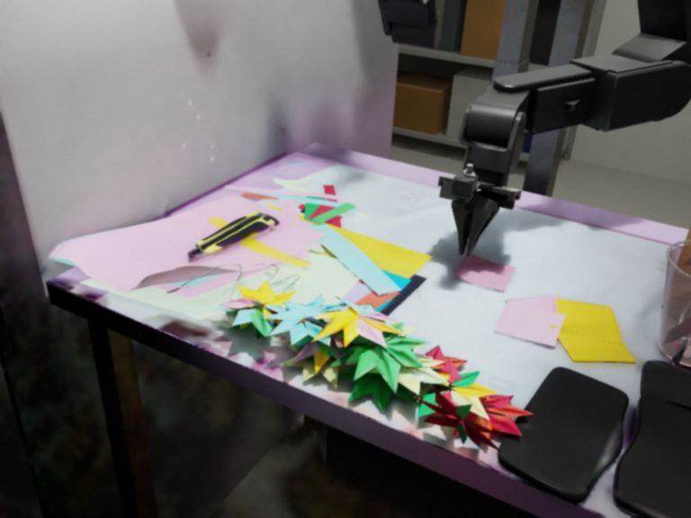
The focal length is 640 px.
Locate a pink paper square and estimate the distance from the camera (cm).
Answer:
[489, 271], 90.0 cm

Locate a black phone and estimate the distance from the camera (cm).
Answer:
(555,434), 61.8 cm

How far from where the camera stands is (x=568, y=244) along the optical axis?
3.239 ft

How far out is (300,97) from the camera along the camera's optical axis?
1.260m

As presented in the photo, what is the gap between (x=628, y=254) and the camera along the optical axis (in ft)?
3.167

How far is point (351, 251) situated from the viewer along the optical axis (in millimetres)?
910

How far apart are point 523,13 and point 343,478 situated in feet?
3.503

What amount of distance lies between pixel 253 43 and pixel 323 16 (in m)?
0.228

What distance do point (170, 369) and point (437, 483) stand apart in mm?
600

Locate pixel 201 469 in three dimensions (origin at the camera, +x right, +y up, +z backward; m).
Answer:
(-0.294, -0.433, -1.322)

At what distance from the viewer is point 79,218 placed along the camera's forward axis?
2.836 feet

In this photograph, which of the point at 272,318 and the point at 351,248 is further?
the point at 351,248

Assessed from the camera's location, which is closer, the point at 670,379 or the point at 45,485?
the point at 670,379

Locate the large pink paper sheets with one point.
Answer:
(140, 263)

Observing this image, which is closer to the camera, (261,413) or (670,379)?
(670,379)

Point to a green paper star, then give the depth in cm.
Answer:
(368, 359), 65.3 cm

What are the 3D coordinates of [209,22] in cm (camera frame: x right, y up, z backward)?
(-20.7, 35.8, -97.8)

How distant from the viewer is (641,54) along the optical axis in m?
0.953

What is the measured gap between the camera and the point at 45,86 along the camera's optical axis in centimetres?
76.5

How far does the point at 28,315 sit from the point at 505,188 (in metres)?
0.644

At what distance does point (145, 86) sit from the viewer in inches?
35.49
